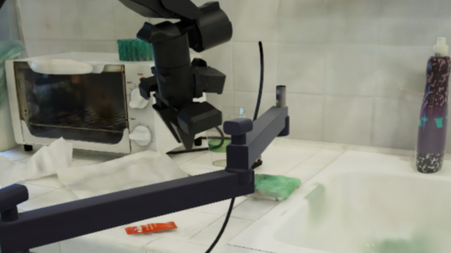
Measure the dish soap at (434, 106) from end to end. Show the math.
Real size ≈ 24.6 cm
Edge pixels: (428, 173), (441, 37)
Size in the image = √((441 − 428)² + (173 − 37)²) = 137 px
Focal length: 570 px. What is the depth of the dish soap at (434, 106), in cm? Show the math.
Depth = focal length × real size / size in the image = 570 × 24.6 / 137 = 102.4 cm
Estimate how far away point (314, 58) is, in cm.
121.5
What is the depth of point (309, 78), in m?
1.234
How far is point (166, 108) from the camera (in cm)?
95.1
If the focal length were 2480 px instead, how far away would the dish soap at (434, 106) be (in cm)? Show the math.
Depth = focal length × real size / size in the image = 2480 × 24.6 / 137 = 445.3 cm
